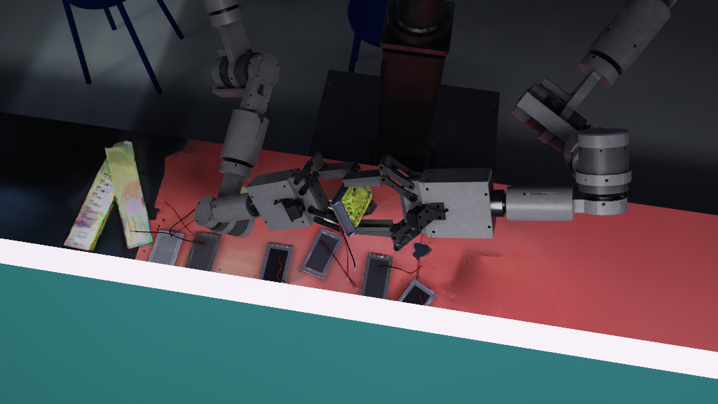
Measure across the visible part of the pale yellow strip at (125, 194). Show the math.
Actual size ≈ 5.9 cm
Edge pixels: (115, 197), (141, 191)
Apparent size = √((141 - 115)² + (197 - 191)²) = 27 px
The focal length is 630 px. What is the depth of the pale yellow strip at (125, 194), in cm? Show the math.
Distance = focal length · actual size / apparent size = 630 · 5.9 / 27 = 137.7 cm
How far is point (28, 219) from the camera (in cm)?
144.6
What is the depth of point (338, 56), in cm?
266.9
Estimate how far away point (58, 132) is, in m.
1.561
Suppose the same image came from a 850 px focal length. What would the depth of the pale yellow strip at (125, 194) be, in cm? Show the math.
Distance = focal length · actual size / apparent size = 850 · 5.9 / 27 = 185.7 cm
